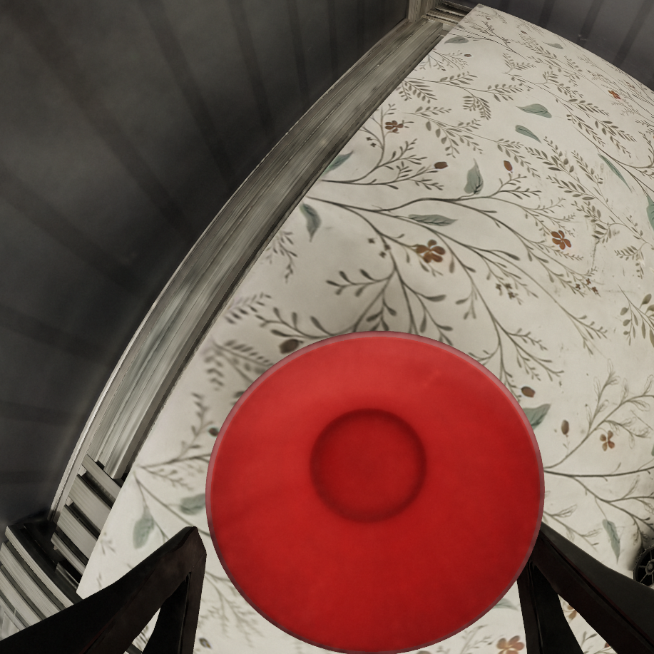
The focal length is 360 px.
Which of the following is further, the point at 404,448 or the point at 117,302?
the point at 117,302

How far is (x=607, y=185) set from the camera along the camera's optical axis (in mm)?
204

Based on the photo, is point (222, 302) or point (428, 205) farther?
point (222, 302)

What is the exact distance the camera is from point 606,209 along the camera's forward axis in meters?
0.197

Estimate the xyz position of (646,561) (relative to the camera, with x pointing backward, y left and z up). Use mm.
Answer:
(-122, -194, -142)

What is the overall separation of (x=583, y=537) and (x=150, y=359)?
0.290 metres

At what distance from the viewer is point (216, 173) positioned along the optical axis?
0.252 meters

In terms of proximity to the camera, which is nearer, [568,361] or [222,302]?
[568,361]

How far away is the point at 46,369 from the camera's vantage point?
183 millimetres

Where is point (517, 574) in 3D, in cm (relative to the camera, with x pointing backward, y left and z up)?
(-6.0, -4.3, -5.6)

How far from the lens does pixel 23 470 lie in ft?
0.598

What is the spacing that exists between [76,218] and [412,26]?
0.404m

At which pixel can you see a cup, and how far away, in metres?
(426, 477), 0.155 metres

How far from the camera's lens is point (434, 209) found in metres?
0.205

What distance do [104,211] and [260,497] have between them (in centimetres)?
18.0

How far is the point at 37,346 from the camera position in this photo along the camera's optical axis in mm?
170

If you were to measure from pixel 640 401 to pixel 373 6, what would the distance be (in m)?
0.442

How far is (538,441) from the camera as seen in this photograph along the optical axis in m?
0.161
